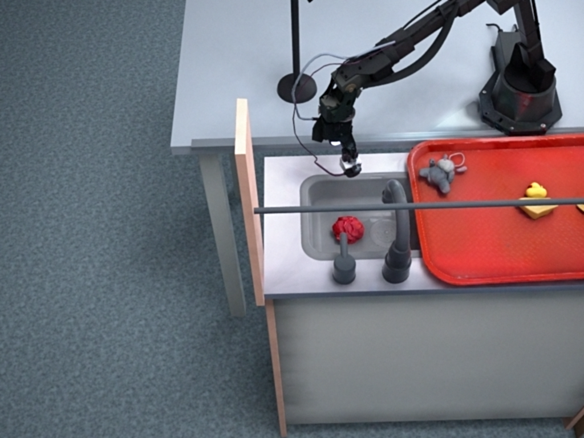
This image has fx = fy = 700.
greater camera distance (the surface at (202, 217), the grey plush toy at (432, 175)):
The surface at (202, 217).
the tap knob at (341, 275) depth value:
1.1 metres.
the surface at (202, 217)–the grey plush toy at (432, 175) distance:
1.1 metres.
camera-to-crumpled red ball at (347, 224) distance:
1.2 metres.
the surface at (438, 177) z distance from camera:
1.2 metres.
farther target (the surface at (151, 239), the surface at (552, 75)):
The surface at (151, 239).
depth at the surface at (145, 76):
2.5 metres.
direct distance the surface at (552, 75)–the tap knob at (341, 275):
0.5 metres.
